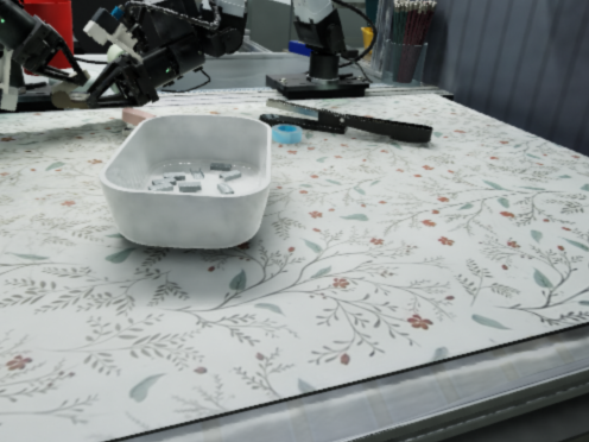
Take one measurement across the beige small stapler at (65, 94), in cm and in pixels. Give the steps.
True size ~ 5.6 cm
Opposite edges: (50, 93), (88, 96)
Size in pixels = sqrt((88 - 50)**2 + (96 - 93)**2) = 38 px
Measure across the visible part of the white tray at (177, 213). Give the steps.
True size ~ 15.8 cm
Opposite edges: (99, 181), (270, 181)
Size in pixels = 270 - 99 = 171 px
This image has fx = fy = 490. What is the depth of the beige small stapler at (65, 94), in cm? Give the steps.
Depth = focal length * true size / size in pixels = 490 * 5.6 / 38 = 72.2 cm
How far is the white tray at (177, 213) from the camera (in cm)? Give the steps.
Depth = focal length * true size / size in pixels = 490 * 15.8 / 171 = 45.3 cm
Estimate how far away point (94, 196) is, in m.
0.577
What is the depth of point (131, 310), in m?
0.397
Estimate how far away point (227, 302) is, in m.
0.412
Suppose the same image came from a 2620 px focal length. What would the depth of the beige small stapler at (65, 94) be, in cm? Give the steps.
Depth = focal length * true size / size in pixels = 2620 * 5.6 / 38 = 386.1 cm
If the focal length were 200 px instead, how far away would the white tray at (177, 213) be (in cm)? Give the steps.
Depth = focal length * true size / size in pixels = 200 * 15.8 / 171 = 18.5 cm
